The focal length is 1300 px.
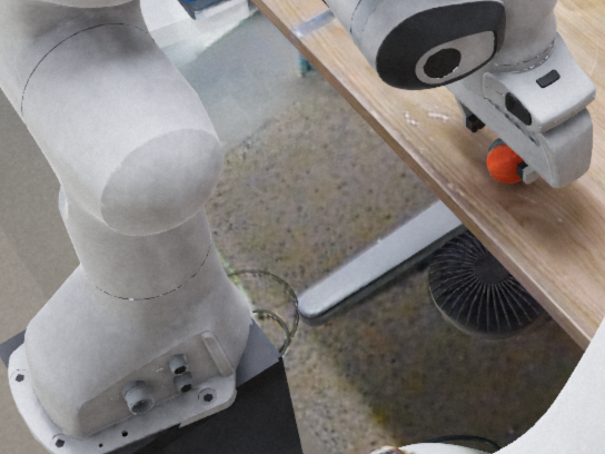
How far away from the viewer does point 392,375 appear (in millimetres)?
2137

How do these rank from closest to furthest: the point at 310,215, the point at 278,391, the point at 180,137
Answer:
the point at 180,137 → the point at 278,391 → the point at 310,215

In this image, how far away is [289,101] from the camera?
8.249 feet

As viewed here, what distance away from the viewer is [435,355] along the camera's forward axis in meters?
2.151

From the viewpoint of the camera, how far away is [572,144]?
1.116m

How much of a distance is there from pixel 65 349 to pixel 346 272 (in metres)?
1.169

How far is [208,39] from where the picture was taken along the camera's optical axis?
263.8 cm

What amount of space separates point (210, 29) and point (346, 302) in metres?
0.740

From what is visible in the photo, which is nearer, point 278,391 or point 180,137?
point 180,137

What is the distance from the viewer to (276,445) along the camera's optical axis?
50.96 inches

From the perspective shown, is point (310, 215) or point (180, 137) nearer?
point (180, 137)

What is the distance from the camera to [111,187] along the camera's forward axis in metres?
0.834

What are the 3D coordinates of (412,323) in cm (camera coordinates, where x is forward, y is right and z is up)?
(219.1, 18.4, -16.1)

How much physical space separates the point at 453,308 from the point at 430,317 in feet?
0.275

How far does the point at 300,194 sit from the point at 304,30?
3.170 feet

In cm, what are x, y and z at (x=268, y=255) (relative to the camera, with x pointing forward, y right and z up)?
(230.3, -6.0, -5.0)

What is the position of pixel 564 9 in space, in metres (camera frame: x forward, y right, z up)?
(1.403, 0.284, 0.236)

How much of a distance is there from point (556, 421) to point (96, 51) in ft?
1.374

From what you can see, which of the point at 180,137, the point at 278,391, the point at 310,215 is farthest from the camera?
the point at 310,215

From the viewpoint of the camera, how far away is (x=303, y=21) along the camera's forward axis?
1.432 metres

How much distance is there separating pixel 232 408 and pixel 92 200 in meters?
0.399

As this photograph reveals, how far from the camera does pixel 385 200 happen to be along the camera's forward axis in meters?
2.349
